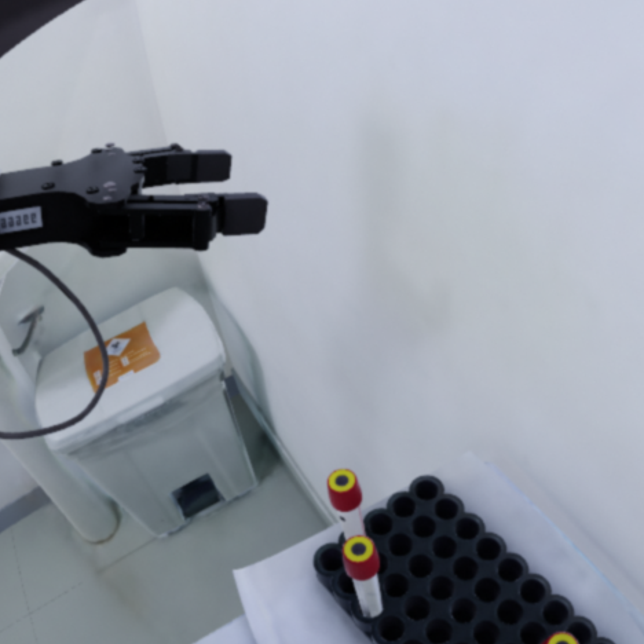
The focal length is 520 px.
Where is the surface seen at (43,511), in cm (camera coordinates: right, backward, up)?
(-83.0, -130.9, -49.8)

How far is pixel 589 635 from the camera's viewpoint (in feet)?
0.69

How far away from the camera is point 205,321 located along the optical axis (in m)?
1.01

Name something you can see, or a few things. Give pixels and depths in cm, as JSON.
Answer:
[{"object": "white bin", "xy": [165, 442], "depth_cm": 99.5}]

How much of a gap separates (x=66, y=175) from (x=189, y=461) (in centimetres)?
92.6

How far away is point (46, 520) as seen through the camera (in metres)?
1.28

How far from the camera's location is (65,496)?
1.10 meters

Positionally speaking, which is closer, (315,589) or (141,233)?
(141,233)

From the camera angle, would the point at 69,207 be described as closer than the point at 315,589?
Yes

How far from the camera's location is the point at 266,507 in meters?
1.22

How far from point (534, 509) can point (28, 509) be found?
4.820 ft

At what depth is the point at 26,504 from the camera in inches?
50.65

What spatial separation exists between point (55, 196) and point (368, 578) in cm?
22.3

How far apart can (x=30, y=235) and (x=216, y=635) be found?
240 mm

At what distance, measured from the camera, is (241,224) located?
0.23 meters

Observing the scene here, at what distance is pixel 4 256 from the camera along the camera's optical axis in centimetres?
71.9

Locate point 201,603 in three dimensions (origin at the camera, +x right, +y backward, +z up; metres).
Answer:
(-0.291, -1.040, -0.617)

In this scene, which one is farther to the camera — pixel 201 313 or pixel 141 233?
pixel 201 313
